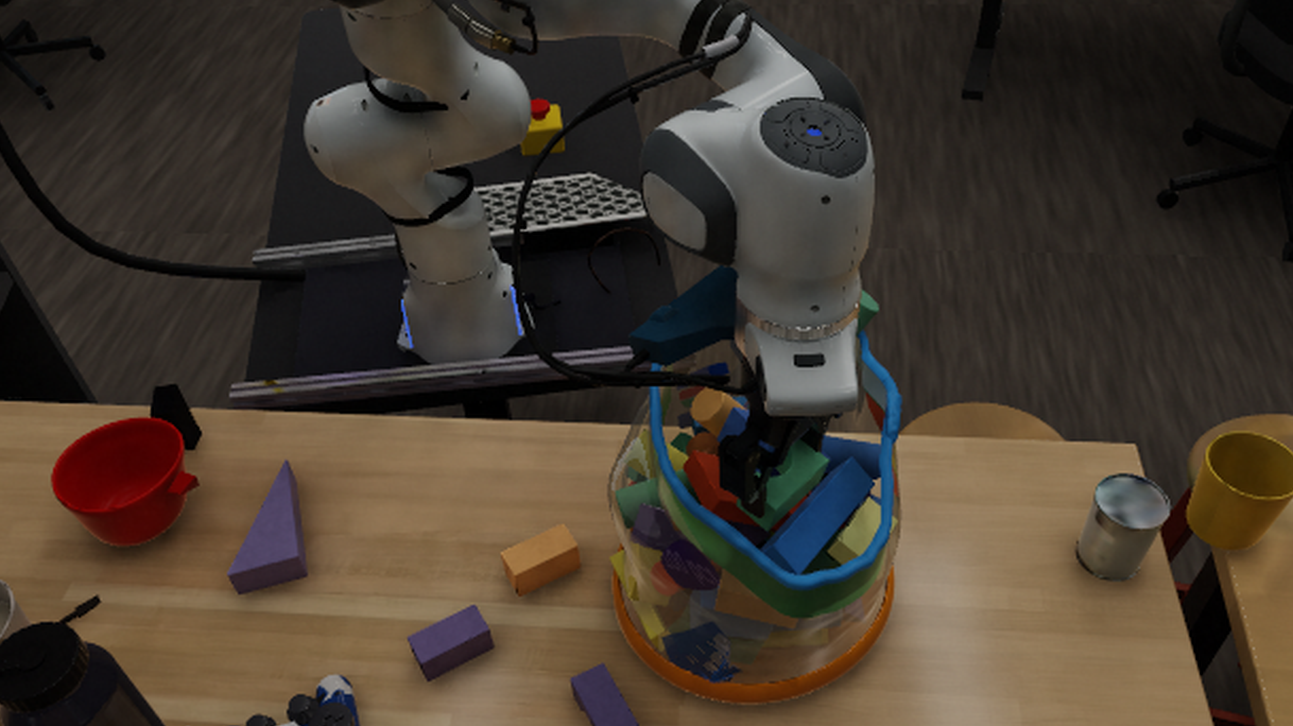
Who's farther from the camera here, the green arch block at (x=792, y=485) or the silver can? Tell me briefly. The silver can is further away.
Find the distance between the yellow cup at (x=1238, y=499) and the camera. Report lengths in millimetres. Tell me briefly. Roughly 1103 mm from the viewpoint.
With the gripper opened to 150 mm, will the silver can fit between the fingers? yes
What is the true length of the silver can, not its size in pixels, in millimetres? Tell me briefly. Roughly 114 mm.
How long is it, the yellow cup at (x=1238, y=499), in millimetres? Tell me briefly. Approximately 126 mm.
